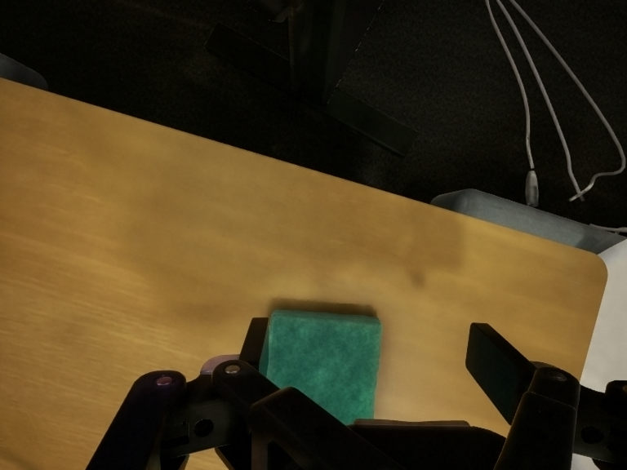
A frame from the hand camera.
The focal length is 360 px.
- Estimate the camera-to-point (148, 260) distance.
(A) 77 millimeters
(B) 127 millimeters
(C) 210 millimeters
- (C) 210 millimeters
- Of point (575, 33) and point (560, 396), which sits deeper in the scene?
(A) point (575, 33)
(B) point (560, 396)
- (A) point (575, 33)
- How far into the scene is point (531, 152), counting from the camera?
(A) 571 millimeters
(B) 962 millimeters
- (B) 962 millimeters
